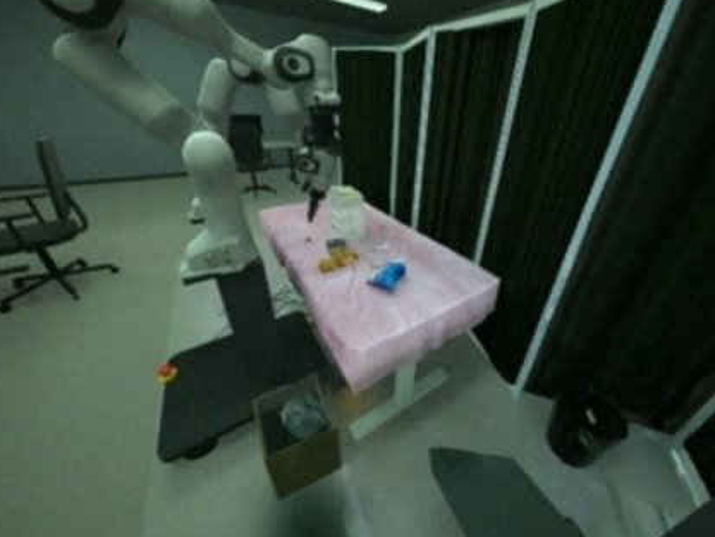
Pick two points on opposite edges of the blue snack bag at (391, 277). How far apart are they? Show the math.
Actual size: about 14.6 cm
Opposite edges: (376, 288), (405, 268)
Size in the image = sqrt((405 - 376)^2 + (288 - 268)^2) = 35 px
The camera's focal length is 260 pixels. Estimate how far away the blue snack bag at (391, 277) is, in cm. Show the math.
Depth = focal length * actual size / size in the image = 260 * 14.6 / 35 = 108.5 cm
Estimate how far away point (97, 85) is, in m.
0.534
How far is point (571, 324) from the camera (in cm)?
109.0
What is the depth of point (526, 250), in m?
1.161
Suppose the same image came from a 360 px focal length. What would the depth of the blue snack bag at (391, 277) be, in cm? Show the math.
Depth = focal length * actual size / size in the image = 360 * 14.6 / 35 = 150.2 cm
